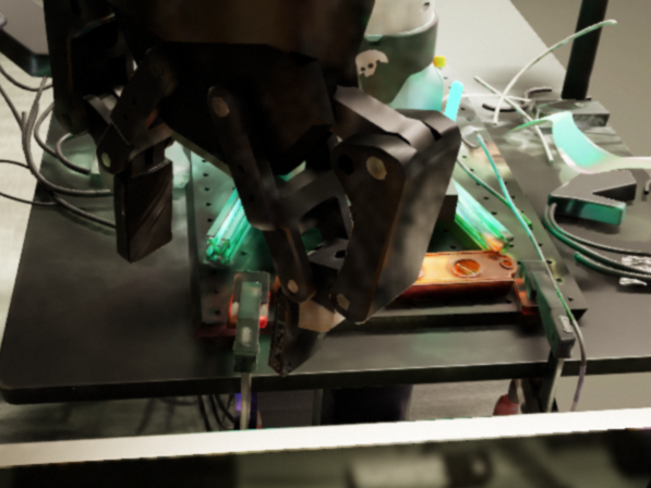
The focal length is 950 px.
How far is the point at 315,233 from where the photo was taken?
811 millimetres

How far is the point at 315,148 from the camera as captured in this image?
0.27 metres

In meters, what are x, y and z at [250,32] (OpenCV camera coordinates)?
(-0.018, -0.051, 0.226)

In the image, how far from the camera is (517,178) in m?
0.93

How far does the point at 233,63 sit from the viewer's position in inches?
10.03

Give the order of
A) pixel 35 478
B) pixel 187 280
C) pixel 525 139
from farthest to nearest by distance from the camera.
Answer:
pixel 525 139 → pixel 187 280 → pixel 35 478

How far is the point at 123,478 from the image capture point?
0.55 metres

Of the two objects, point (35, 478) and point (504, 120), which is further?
point (504, 120)

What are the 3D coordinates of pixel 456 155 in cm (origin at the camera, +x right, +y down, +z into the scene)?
(3.4, -2.3, 24.8)

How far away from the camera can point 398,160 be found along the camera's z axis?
0.23m

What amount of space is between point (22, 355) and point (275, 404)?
1155mm

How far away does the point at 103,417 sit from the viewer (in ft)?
5.76

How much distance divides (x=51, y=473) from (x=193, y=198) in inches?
13.89

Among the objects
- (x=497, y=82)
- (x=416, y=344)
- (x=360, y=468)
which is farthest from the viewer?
(x=497, y=82)

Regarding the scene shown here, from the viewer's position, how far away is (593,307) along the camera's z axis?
2.529 ft

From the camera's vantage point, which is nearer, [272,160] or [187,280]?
[272,160]

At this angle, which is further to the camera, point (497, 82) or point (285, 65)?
point (497, 82)

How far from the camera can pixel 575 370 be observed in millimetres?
726

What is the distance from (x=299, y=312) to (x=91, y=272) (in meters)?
0.51

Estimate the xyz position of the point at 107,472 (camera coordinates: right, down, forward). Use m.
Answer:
(-0.126, 0.132, 0.545)

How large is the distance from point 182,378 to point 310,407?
1.16 m

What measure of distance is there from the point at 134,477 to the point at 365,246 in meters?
0.35

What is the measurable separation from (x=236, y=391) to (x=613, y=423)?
26.4 cm
